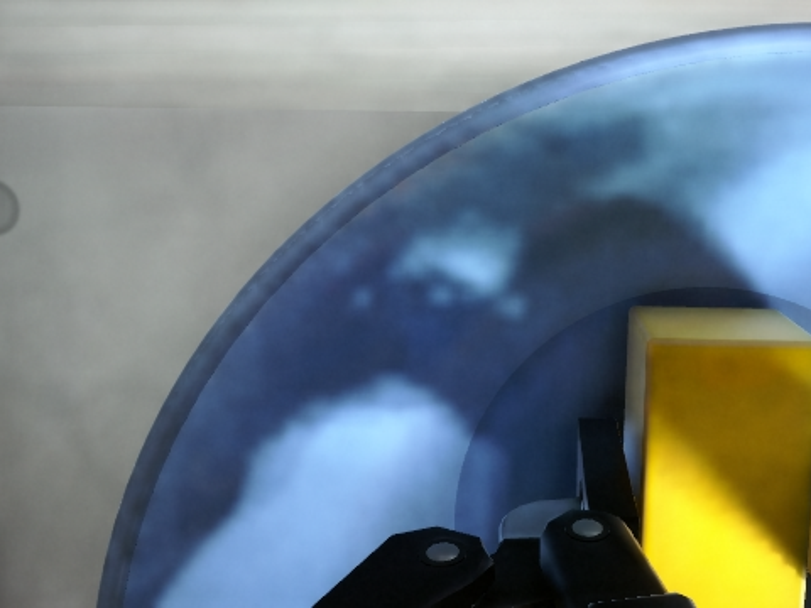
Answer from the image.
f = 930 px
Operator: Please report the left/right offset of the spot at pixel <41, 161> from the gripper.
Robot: left: 118 millimeters
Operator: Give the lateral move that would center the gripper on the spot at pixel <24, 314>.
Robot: left: 123 millimeters
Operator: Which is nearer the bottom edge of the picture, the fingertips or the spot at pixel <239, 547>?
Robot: the spot at pixel <239, 547>
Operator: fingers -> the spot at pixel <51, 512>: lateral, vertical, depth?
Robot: left: 122 millimeters; down: 13 millimeters; forward: 8 millimeters
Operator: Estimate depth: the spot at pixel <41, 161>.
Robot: about 166 millimeters
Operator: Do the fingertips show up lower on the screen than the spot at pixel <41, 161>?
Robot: yes
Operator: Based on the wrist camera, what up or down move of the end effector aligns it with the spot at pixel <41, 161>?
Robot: up: 53 millimeters
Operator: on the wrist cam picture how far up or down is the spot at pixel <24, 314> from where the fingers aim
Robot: up: 25 millimeters
